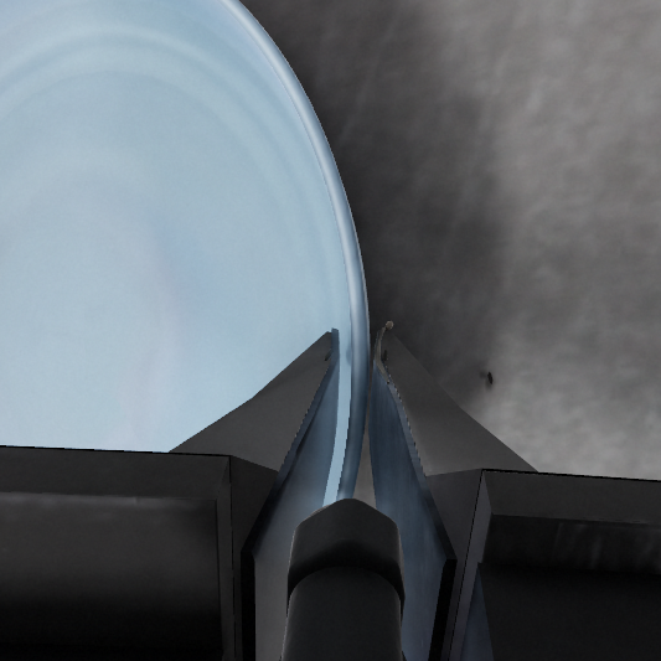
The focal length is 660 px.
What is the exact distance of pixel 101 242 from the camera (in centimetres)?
18.0

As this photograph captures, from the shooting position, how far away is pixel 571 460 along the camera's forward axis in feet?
0.455

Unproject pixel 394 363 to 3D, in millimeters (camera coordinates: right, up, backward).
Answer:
(11, -5, -114)

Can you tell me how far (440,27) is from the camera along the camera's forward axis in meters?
0.145

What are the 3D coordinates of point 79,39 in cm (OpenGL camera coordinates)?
(-6.7, 7.9, -17.6)

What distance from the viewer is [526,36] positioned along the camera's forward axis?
136mm

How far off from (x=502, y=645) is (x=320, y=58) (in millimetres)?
145

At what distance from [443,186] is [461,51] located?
31 millimetres

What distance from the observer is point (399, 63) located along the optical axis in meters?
0.151

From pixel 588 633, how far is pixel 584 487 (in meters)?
0.011

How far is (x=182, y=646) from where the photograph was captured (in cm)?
6.3

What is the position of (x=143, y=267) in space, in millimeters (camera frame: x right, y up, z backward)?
(-48, 17, -173)

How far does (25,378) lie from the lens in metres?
0.199

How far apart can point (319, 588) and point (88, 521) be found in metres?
0.020

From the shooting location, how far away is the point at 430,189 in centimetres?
15.0

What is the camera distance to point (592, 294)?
134 millimetres

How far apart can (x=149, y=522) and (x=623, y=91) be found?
0.398 ft

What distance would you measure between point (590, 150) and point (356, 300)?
6.1 cm
